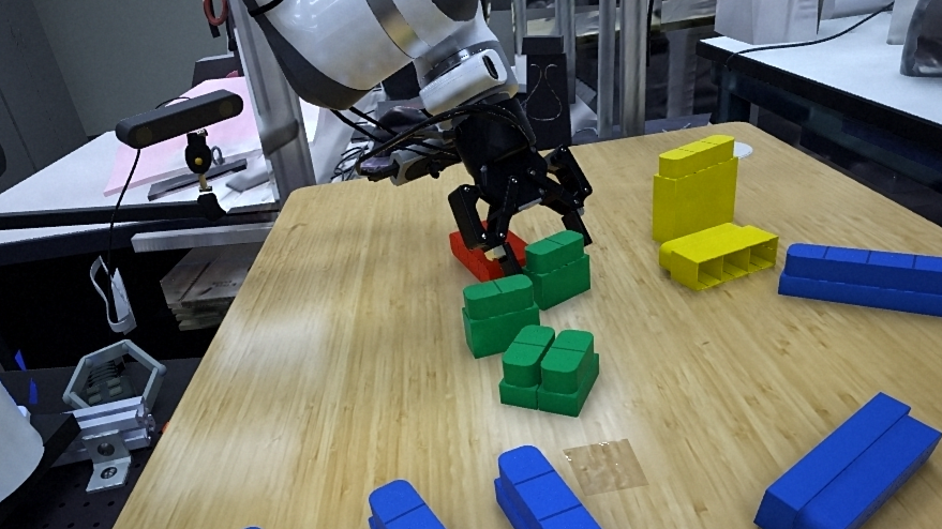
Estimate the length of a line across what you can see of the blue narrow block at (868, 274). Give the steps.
Real size: about 4.8 cm
Opposite edges: (865, 306), (872, 250)
Size in the image = sqrt((872 - 865)^2 + (306 - 250)^2) = 56 px
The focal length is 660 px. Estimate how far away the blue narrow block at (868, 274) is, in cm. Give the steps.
Depth = focal length * real size / size in the image = 660 * 4.8 / 56 = 56.6 cm
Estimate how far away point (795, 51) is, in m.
1.28
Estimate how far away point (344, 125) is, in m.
1.83
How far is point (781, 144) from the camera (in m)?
0.96
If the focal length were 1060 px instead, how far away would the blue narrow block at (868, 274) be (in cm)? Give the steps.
Depth = focal length * real size / size in the image = 1060 * 4.8 / 56 = 90.9 cm
